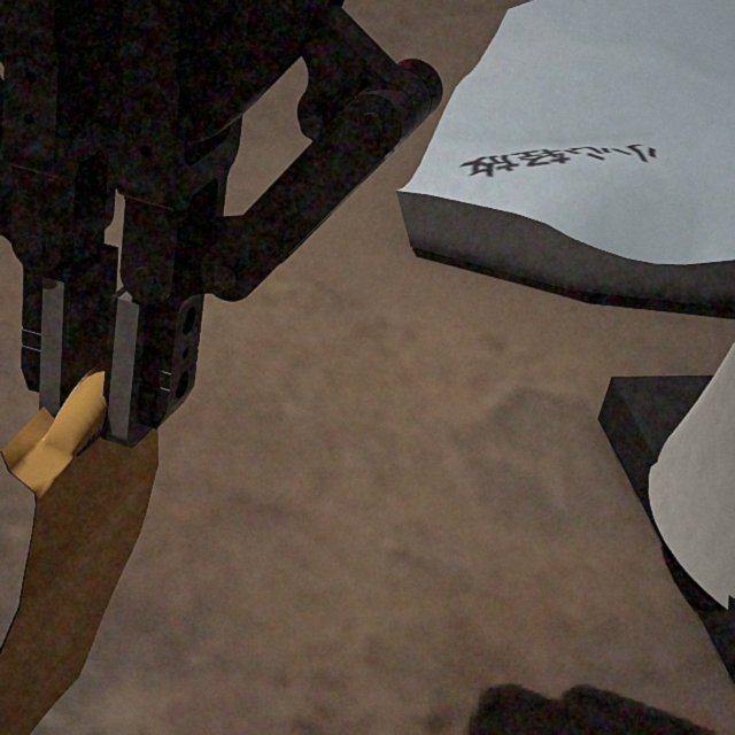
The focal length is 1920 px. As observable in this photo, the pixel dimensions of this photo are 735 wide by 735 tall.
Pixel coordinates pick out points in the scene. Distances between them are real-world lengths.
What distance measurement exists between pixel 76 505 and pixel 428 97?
128 mm

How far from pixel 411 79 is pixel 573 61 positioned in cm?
55.6

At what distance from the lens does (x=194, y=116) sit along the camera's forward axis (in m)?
0.38

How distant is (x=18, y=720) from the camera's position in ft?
1.55

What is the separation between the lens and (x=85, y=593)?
0.48 metres

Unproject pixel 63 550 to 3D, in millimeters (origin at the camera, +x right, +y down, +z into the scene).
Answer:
(-69, 42, 435)

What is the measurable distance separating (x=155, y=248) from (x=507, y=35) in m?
0.60

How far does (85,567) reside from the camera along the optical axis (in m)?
0.46

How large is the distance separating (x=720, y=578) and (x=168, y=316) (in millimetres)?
323

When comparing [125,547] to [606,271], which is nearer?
[125,547]

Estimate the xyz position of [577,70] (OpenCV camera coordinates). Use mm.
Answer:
(99, -140, 905)

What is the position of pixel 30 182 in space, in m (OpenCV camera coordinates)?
(-0.070, -0.038, 0.396)

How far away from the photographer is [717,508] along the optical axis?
2.195 ft

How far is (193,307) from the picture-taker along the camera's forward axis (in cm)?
41.2

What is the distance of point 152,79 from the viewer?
37.0 cm

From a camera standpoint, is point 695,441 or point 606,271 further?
point 606,271

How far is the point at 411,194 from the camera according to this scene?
81.8cm

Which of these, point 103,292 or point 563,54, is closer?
point 103,292

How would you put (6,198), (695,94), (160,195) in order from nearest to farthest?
1. (160,195)
2. (6,198)
3. (695,94)

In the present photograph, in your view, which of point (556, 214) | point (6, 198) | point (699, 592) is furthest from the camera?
point (556, 214)

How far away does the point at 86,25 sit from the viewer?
0.38 metres

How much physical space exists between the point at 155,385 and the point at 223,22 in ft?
0.28

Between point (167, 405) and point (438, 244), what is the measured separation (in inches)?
17.14
